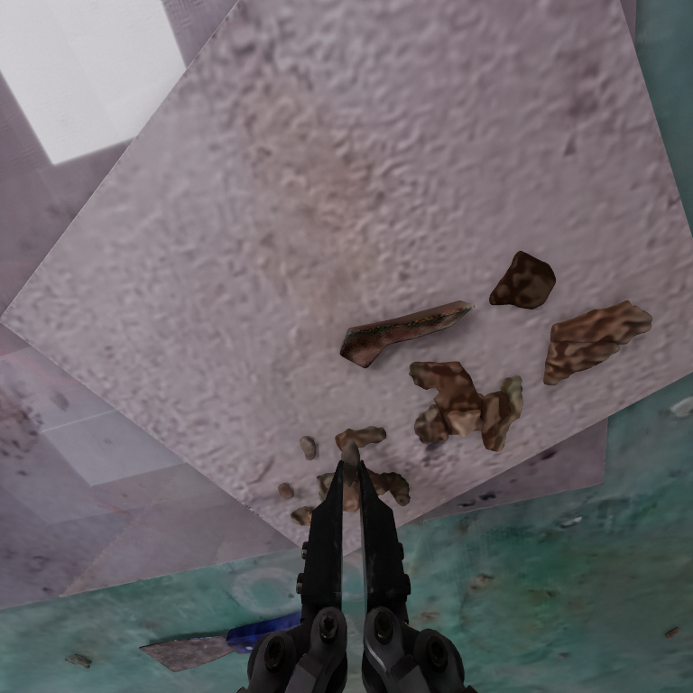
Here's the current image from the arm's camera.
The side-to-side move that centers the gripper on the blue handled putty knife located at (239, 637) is 0.112 m left.
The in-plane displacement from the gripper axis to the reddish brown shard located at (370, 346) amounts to 0.010 m right and 0.065 m up.
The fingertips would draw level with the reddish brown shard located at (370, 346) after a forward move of 0.007 m.
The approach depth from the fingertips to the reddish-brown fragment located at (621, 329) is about 0.012 m.
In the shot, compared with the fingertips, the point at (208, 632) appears lower.
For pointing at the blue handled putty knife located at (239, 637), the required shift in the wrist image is down.
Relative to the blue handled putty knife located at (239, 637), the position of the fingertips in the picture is higher.
